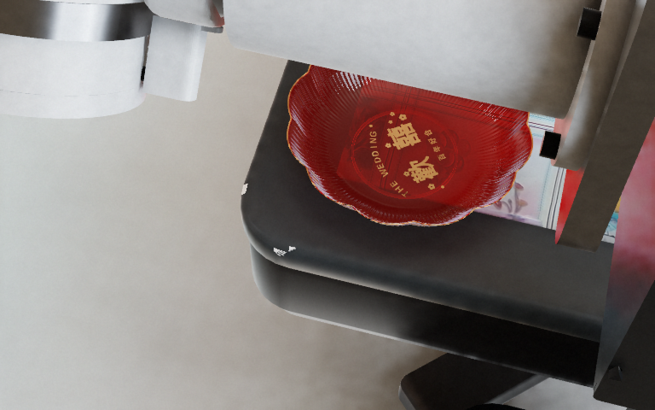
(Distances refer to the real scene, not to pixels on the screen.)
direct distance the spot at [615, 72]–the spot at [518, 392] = 1.313 m.
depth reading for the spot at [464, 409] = 1.607 m.
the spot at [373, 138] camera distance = 1.037 m.
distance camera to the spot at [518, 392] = 1.658 m.
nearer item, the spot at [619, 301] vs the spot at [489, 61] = The spot at [489, 61].
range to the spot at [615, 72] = 0.391 m.
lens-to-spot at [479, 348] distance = 1.051 m.
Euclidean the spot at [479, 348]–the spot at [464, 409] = 0.578 m.
